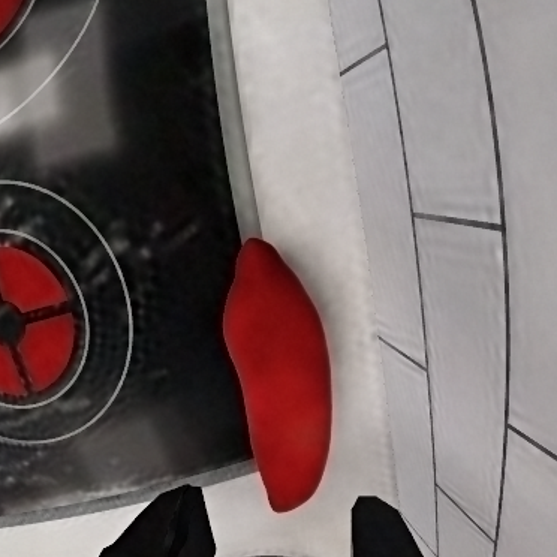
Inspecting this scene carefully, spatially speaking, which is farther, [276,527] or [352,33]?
[276,527]

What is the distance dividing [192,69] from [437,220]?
8.7 centimetres

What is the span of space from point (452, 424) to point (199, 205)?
103mm

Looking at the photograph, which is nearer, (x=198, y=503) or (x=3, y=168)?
(x=198, y=503)

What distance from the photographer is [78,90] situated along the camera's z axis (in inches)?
4.40

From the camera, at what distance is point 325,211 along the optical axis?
0.467 feet

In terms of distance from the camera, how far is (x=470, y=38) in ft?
0.227

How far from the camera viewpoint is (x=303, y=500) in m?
0.132

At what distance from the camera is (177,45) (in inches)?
4.56

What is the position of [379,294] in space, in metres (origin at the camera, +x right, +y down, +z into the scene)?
(0.036, 0.006, 0.147)

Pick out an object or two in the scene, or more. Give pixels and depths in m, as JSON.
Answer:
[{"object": "red chili", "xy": [280, 309], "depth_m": 0.115}]

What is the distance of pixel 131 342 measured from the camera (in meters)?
0.131

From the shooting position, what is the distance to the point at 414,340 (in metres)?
0.128

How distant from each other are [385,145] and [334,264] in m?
0.047

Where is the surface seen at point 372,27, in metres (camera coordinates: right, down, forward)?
(0.025, -0.073, 0.105)

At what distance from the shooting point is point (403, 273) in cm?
12.5

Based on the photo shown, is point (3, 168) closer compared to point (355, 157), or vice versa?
point (3, 168)

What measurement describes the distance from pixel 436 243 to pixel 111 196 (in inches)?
3.78
